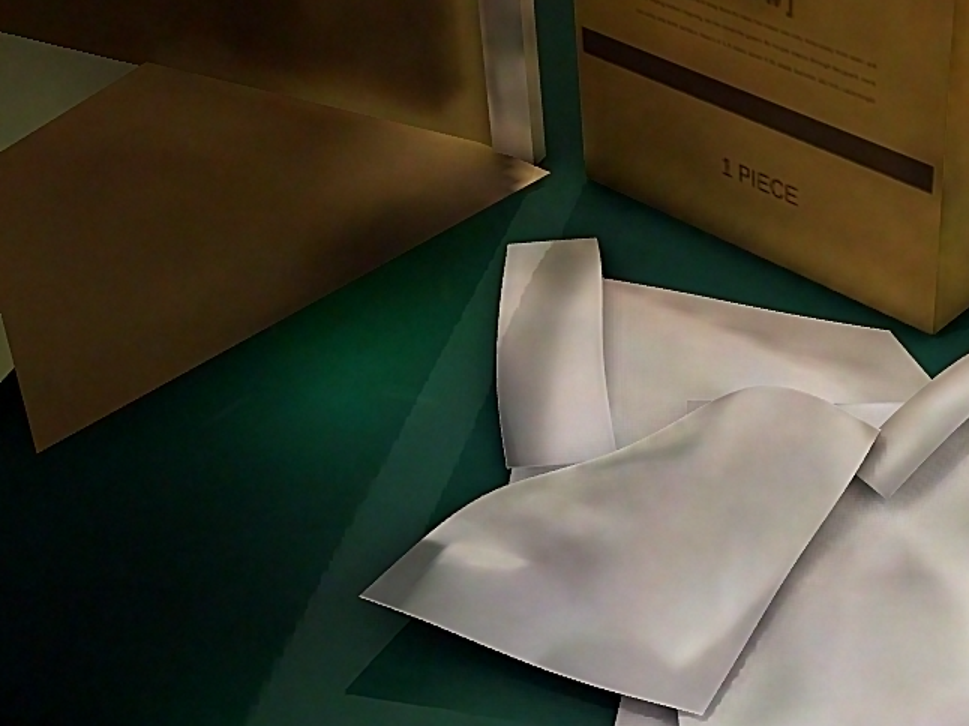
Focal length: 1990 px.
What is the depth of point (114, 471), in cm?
68.7
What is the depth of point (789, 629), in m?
0.593
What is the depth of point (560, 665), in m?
0.587
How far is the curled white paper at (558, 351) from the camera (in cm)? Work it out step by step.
Physical span ~ 3.8 cm
Edge pixels: (496, 357), (602, 348)
Apparent span = sqrt((602 - 496)**2 + (357 - 348)**2) = 106 px
Depth = focal length * physical span / apparent span = 1990 * 3.8 / 106 = 71.3 cm
